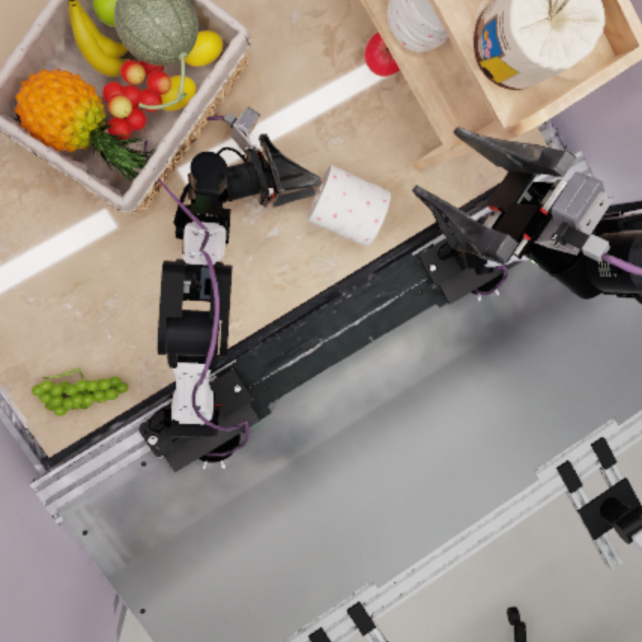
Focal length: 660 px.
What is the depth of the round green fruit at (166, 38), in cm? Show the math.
True span: about 11.0 cm
Endpoints: (128, 50), (198, 29)
Apparent span = sqrt((198 - 128)^2 + (50 - 29)^2) = 73 px
Distance from the camera = focal length * true span / apparent span = 660 * 11.0 / 73 = 99.5 cm
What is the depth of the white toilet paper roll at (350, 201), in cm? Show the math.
True span: about 10.6 cm
Endpoints: (337, 234), (361, 179)
Apparent span = sqrt((361 - 337)^2 + (234 - 179)^2) = 60 px
Distance from the camera = focal length * true span / apparent span = 660 * 10.6 / 60 = 116.6 cm
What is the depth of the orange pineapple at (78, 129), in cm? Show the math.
True span: about 10.1 cm
Endpoints: (64, 150), (101, 97)
Apparent span = sqrt((101 - 64)^2 + (150 - 97)^2) = 65 px
Distance from the camera = focal length * true span / apparent span = 660 * 10.1 / 65 = 102.6 cm
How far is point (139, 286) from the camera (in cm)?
119.9
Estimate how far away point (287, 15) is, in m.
1.201
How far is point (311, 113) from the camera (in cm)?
122.7
